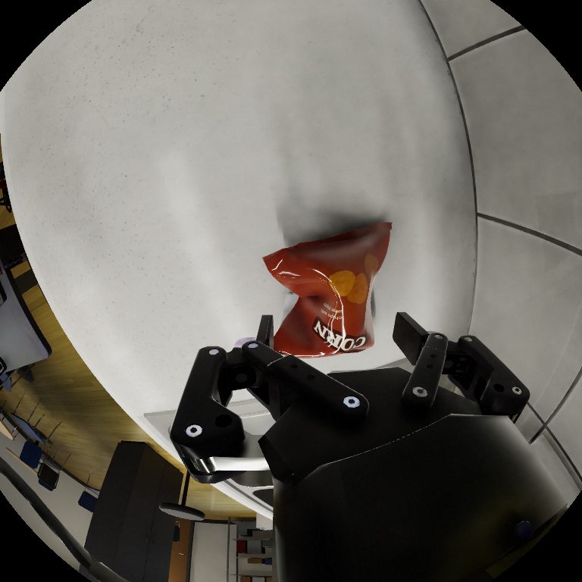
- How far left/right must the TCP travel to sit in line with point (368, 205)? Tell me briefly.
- Probably 5.1cm right.
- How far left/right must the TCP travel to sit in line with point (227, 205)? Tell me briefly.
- Probably 9.0cm left.
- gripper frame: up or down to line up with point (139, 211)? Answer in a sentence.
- It's up.
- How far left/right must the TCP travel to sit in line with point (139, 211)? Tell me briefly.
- Probably 19.0cm left.
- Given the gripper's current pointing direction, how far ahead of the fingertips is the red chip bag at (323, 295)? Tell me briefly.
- 5.4cm or so.
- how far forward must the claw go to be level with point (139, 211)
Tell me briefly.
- Something like 7.4cm.
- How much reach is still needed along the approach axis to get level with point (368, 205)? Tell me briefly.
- Roughly 8.8cm.
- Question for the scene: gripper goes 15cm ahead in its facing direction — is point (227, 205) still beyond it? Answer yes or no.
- No
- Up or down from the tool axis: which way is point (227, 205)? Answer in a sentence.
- Move the gripper up.
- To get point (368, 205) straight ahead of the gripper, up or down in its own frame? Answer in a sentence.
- Move the gripper up.
